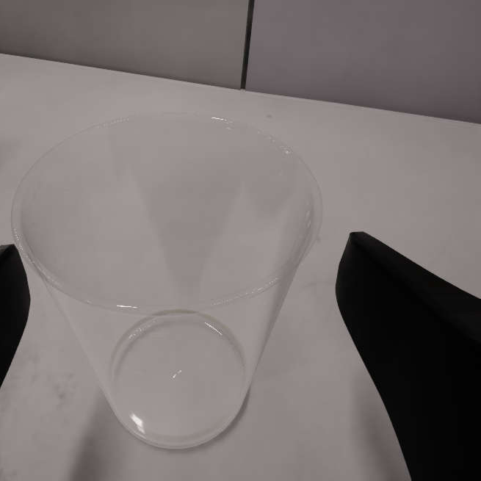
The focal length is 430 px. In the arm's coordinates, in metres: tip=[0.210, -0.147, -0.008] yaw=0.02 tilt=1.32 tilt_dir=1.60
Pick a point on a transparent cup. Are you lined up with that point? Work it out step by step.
Transparent cup: at (131, 234)
Where the gripper would land, going straight down: (187, 379)
Offset right in the picture: about -0.019 m
Offset up in the picture: about 0.030 m
Picture right, in the arm's axes = (cos(yaw), sin(yaw)) = (cos(0.02), sin(0.02)) = (1.000, 0.020)
Picture up, in the arm's axes = (-sin(yaw), cos(yaw)) = (-0.020, 1.000)
Move = offset right * picture right + offset up * picture up = -0.019 * (1.000, 0.020) + 0.030 * (-0.020, 1.000) = (-0.020, 0.030) m
Goal = tip + move = (0.210, -0.147) + (-0.020, 0.030) = (0.190, -0.117) m
Distance to move = sqrt((-0.020)^2 + 0.030^2) = 0.036 m
Lined up (within 0.02 m)? 0.036 >= 0.02, so no
